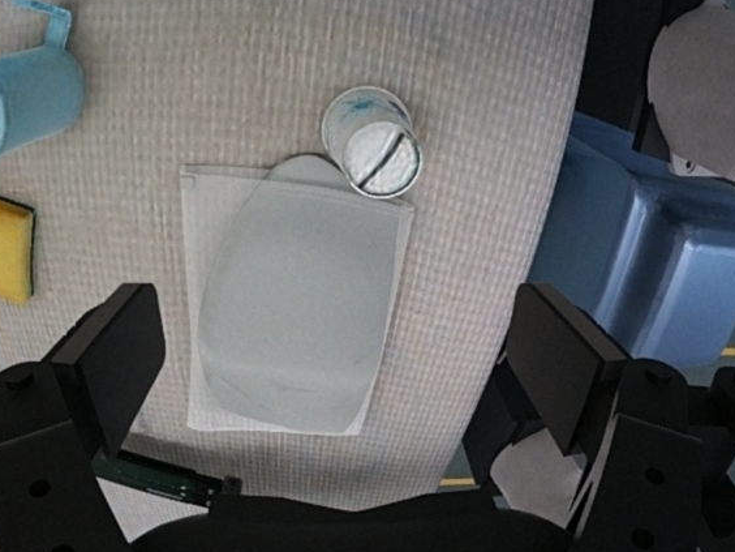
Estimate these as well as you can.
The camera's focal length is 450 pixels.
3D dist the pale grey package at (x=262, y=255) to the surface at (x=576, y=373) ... 287 millimetres
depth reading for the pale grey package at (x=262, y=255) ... 334 millimetres
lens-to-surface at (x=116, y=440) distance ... 71 millimetres
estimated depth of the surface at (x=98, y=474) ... 446 millimetres
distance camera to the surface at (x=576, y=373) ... 76 millimetres
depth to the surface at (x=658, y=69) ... 307 millimetres
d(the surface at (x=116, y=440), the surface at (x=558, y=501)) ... 521 millimetres
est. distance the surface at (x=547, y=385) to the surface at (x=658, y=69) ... 369 millimetres
